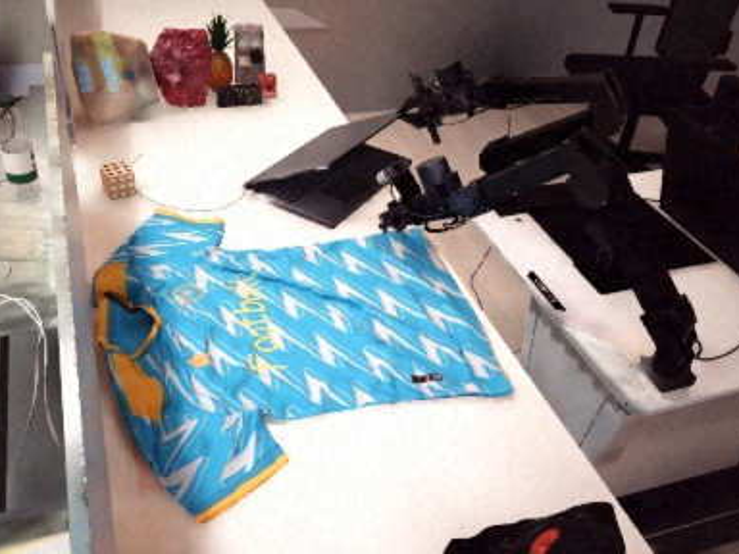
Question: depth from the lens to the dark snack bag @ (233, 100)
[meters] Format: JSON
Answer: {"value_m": 2.05}

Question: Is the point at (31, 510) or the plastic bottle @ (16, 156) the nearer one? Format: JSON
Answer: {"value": "point at (31, 510)"}

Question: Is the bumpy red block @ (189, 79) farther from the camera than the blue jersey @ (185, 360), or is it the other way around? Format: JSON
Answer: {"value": "bumpy red block"}

